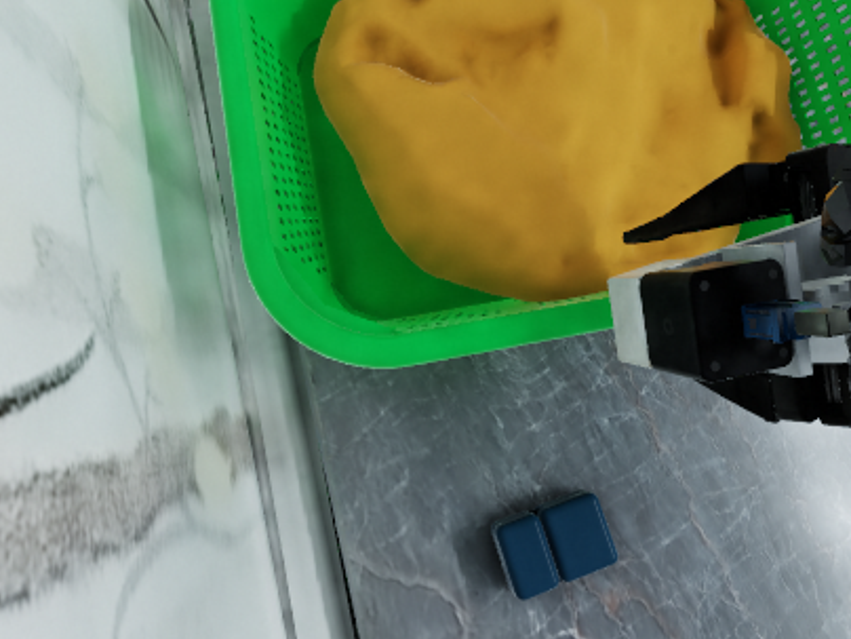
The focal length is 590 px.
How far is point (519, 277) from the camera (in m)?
0.309
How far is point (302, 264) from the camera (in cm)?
30.7
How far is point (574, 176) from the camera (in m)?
0.342
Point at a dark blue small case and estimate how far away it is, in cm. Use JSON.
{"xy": [584, 547], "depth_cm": 32.9}
